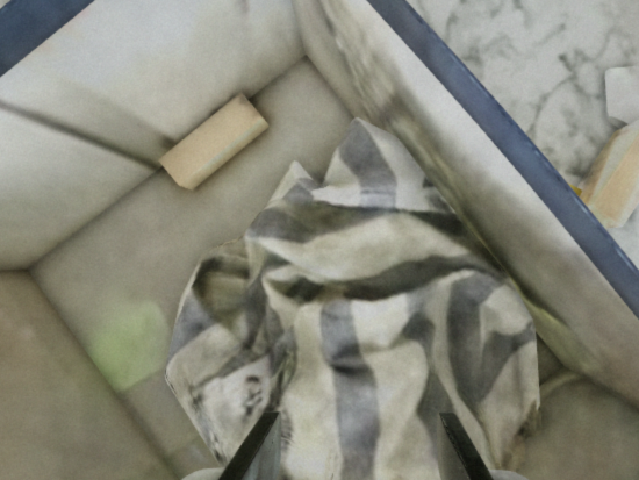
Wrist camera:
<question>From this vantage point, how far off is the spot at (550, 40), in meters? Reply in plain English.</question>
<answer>In this image, the depth of the spot at (550, 40) is roughly 0.195 meters.</answer>
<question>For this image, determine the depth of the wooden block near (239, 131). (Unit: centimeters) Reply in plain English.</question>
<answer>From the lens, the wooden block near (239, 131) is about 21.7 centimeters away.</answer>
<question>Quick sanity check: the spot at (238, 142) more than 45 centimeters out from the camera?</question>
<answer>No.</answer>
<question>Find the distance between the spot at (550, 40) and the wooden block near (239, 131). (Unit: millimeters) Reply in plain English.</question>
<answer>In the real scene, the spot at (550, 40) and the wooden block near (239, 131) are separated by 244 millimeters, point to point.</answer>
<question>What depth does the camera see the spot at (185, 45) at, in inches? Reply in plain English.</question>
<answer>The depth of the spot at (185, 45) is 6.8 inches.</answer>
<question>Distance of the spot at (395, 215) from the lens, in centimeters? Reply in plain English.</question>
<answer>The camera sees the spot at (395, 215) at a depth of 14.2 centimeters.</answer>
